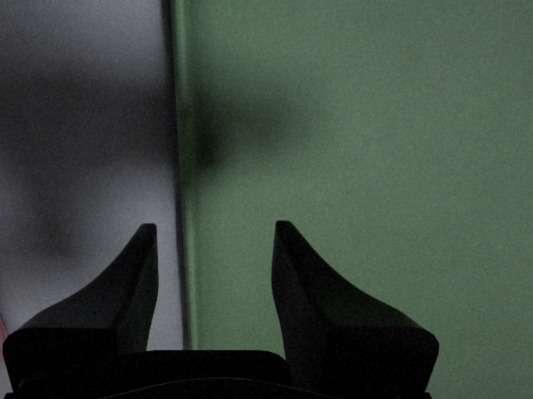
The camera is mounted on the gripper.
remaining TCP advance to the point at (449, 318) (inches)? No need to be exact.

2 inches

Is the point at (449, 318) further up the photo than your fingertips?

no

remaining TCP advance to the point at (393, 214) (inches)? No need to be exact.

2 inches

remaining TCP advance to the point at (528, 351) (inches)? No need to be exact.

2 inches

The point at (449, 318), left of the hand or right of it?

right

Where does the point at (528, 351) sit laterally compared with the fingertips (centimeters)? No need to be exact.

18 centimeters right

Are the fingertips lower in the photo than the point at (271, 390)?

no

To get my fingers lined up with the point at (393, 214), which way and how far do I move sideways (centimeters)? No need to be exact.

8 centimeters right

